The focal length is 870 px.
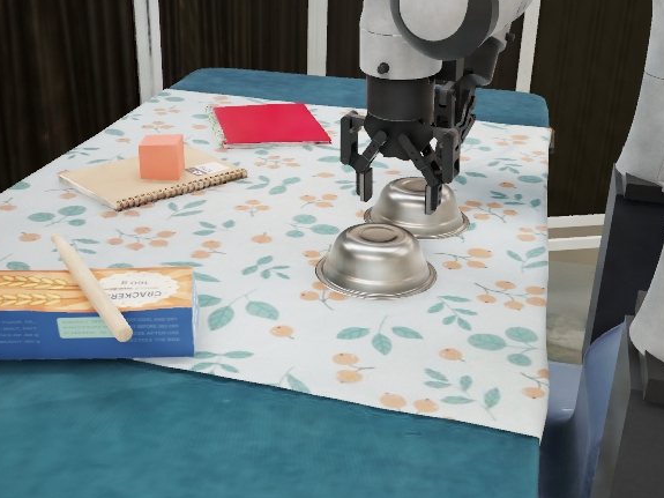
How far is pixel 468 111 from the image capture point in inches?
44.88

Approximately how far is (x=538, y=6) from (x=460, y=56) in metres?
1.46

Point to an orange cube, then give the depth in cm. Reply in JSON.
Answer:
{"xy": [156, 160], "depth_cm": 115.2}

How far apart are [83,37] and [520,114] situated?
83.9cm

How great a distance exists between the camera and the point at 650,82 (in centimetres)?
116.7

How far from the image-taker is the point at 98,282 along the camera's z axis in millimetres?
782

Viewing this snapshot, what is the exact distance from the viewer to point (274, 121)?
1428 mm

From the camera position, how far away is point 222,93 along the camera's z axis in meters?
1.63

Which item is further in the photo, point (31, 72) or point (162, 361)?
point (31, 72)

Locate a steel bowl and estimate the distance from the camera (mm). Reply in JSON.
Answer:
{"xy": [392, 255], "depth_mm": 897}

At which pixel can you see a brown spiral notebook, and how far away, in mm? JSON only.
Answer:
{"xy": [121, 194], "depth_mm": 1112}

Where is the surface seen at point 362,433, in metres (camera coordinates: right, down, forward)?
(0.024, 0.146, 0.690)

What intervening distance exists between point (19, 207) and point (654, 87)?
840mm

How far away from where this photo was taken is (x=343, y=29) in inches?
84.66

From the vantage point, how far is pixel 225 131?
1.38 meters

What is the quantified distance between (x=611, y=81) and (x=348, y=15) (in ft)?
2.35

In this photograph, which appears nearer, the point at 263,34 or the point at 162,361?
the point at 162,361

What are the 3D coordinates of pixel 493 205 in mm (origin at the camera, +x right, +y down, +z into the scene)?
(212, -57, 1140)

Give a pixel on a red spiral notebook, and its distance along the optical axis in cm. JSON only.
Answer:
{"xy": [265, 117], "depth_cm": 145.1}

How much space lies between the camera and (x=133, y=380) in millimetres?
750

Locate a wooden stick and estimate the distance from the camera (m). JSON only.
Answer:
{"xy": [111, 318], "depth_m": 0.718}

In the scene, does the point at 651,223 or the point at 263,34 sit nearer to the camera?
the point at 651,223
